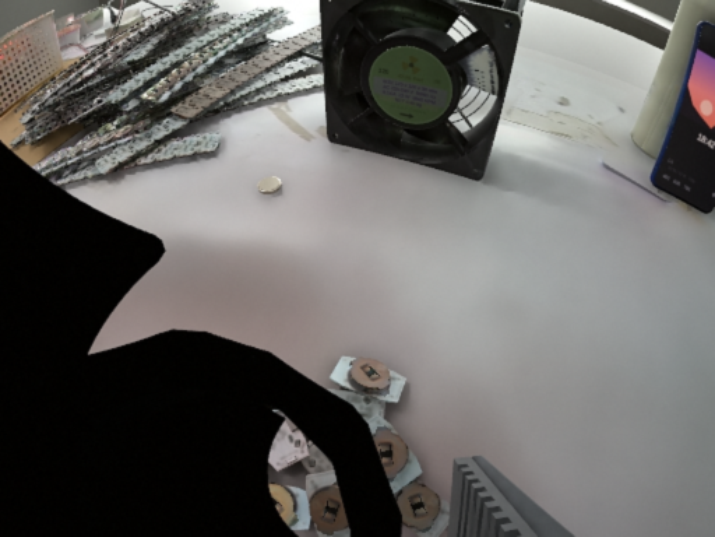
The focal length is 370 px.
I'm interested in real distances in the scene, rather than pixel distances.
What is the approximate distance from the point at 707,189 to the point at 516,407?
0.934 ft

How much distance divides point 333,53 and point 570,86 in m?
0.332

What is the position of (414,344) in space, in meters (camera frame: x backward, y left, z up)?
(-0.170, -0.027, -0.036)

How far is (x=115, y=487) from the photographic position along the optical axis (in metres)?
0.014

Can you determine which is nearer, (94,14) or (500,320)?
(500,320)

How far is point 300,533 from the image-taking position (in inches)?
4.67

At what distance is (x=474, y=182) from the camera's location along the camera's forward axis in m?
0.243

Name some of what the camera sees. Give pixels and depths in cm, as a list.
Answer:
- long perforated strip (229, 39): 34.5 cm
- black box fan (400, 69): 20.3 cm

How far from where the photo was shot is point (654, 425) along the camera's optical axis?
13.5 cm

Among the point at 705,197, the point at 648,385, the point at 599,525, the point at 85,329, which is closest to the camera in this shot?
the point at 85,329

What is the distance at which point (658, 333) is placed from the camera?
0.550ft

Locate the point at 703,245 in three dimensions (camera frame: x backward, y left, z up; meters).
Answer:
(-0.211, -0.287, 0.019)

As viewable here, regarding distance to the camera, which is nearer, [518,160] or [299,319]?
[299,319]

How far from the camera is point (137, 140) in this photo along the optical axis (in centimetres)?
26.9

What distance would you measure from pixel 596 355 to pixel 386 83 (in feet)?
0.663

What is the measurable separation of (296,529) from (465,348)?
0.110 m

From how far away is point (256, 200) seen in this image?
232mm

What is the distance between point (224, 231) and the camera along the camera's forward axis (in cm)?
21.5
